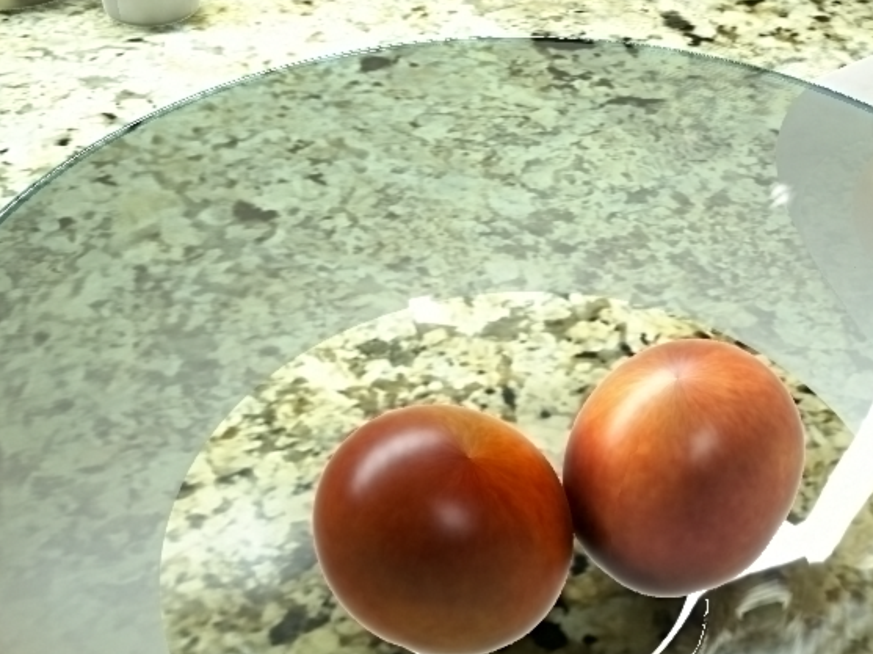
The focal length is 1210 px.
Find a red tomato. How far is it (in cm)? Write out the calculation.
Position in the image: (408, 526)
Edge pixels: (311, 531), (573, 531)
Size in pixels = 573 − 311 = 262 px
True size ≈ 6.6 cm
Depth = focal length × true size / size in pixels = 1210 × 6.6 / 262 = 30.5 cm
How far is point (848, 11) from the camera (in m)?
0.648
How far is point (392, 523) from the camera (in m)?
0.288
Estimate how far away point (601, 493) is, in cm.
31.2
